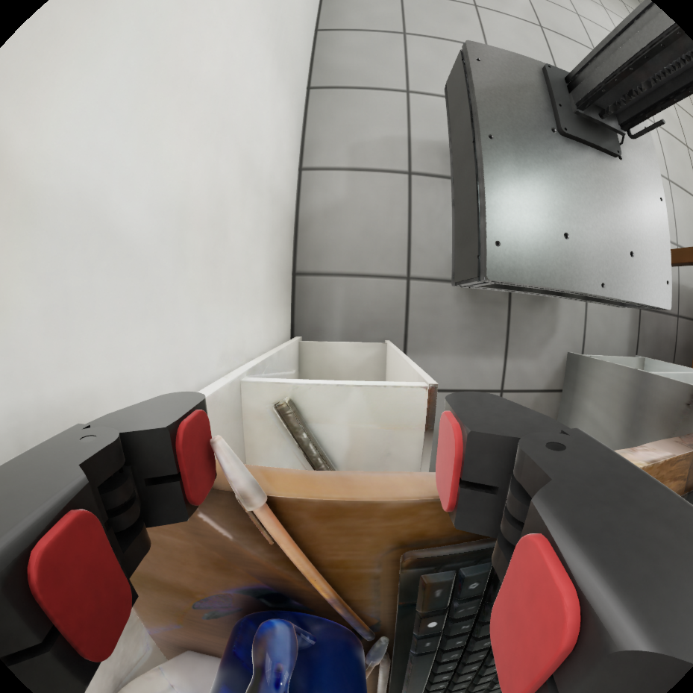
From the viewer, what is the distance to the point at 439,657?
0.123 m

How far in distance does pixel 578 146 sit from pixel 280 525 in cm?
73.2

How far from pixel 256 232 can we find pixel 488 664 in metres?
0.616

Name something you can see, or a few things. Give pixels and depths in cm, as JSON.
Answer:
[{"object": "orange pen", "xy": [291, 544], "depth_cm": 12.4}]

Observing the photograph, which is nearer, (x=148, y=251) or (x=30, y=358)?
(x=30, y=358)

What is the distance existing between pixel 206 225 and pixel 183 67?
181 mm

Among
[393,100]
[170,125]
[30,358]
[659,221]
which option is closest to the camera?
[30,358]

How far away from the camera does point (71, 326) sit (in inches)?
5.58

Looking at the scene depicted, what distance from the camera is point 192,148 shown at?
0.256 m

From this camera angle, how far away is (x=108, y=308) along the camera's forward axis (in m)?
0.177

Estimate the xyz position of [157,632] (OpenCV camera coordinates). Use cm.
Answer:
(-15.5, 23.0, 15.1)

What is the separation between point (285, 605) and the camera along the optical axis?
0.456 feet

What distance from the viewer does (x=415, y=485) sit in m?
0.141

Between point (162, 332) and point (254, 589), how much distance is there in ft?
0.714

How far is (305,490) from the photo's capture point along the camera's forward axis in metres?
0.135

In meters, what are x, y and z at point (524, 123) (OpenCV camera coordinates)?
(0.320, -0.408, 0.420)

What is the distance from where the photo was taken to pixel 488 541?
0.405 feet

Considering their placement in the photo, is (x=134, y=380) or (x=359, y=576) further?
(x=134, y=380)
